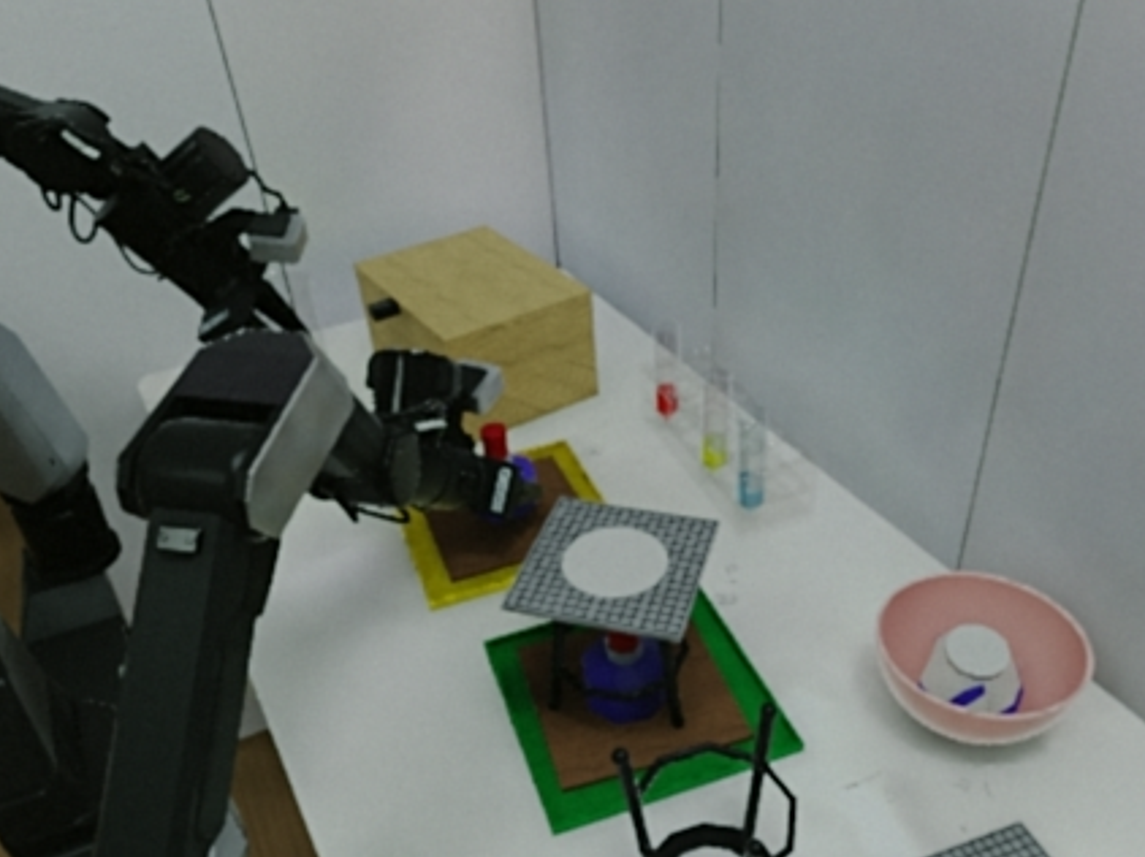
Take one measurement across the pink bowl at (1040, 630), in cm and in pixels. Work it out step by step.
True size ≈ 15.0 cm
Opposite edges: (879, 657), (1092, 657)
Size in the image = 1092 − 879 = 213 px
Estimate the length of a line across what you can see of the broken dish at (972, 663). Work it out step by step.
True size ≈ 6.6 cm
Opposite edges: (931, 656), (1019, 678)
Size in the image = √((1019 − 931)² + (678 − 656)²) = 91 px
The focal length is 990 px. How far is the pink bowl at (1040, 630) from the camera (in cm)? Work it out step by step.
Distance from the camera = focal length × true size / size in the image = 990 × 15.0 / 213 = 69.7 cm
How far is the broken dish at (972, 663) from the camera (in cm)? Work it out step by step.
Distance from the camera = focal length × true size / size in the image = 990 × 6.6 / 91 = 71.8 cm
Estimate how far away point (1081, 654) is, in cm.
71.2
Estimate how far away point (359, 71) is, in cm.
119.1
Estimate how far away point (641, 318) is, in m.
1.279
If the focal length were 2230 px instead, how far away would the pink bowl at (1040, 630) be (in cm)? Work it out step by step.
Distance from the camera = focal length × true size / size in the image = 2230 × 15.0 / 213 = 157.0 cm
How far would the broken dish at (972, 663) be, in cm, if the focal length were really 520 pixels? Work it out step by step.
Distance from the camera = focal length × true size / size in the image = 520 × 6.6 / 91 = 37.7 cm
